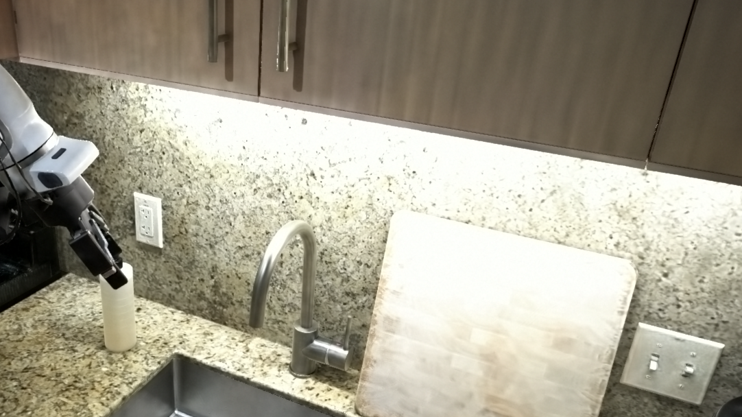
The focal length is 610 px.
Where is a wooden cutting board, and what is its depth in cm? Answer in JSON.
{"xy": [522, 404], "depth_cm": 98.4}
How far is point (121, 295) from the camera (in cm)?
117.3
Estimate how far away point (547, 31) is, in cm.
60.0
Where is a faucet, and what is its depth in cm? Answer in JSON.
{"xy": [302, 225], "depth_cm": 101.3}
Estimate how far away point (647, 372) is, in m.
0.963
